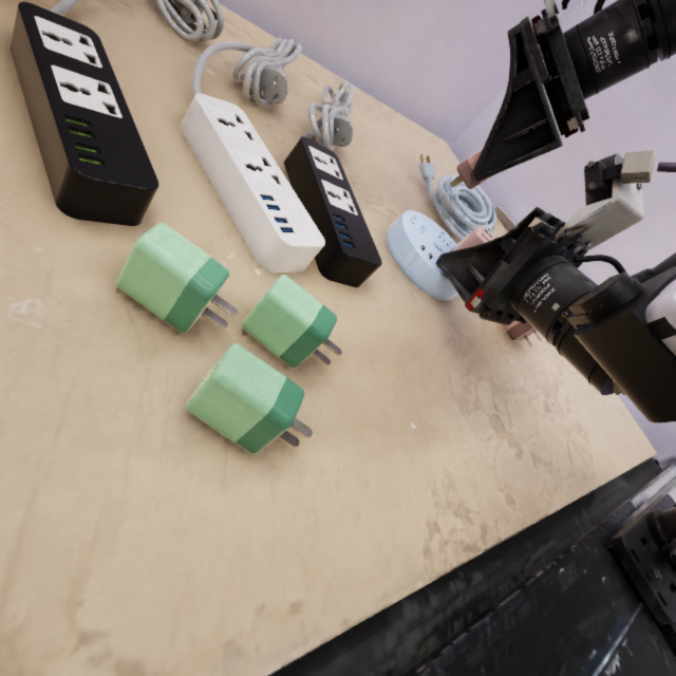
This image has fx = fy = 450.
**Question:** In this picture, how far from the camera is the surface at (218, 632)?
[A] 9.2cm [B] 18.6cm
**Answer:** [B]

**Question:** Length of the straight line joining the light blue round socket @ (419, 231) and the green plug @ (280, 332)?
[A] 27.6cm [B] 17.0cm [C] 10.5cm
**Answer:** [A]

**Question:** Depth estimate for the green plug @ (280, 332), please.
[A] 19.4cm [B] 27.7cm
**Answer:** [B]

